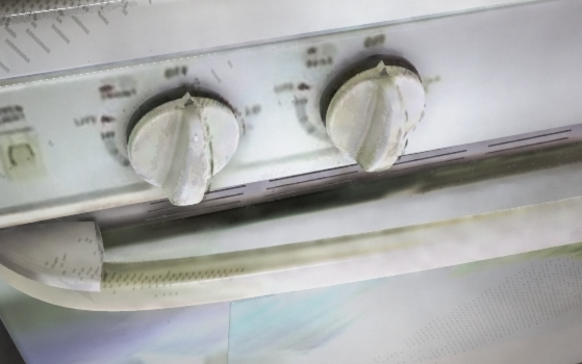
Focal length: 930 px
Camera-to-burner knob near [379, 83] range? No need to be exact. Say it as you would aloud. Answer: forty-one centimetres
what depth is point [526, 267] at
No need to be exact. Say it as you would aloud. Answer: sixty-nine centimetres
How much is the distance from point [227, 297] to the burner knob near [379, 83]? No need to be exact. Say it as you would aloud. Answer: fourteen centimetres
